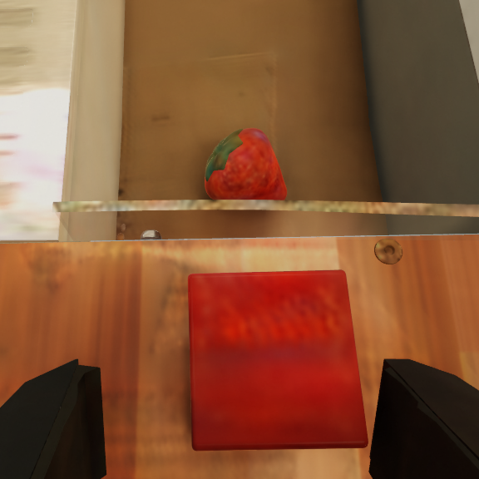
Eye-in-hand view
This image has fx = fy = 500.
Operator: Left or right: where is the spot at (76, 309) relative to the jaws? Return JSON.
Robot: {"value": "left"}
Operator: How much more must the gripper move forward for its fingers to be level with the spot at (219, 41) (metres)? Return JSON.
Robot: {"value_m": 0.259}
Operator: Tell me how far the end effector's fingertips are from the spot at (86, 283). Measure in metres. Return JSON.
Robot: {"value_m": 0.074}
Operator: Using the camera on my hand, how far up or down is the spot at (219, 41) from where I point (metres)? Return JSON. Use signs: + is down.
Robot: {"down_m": -0.076}
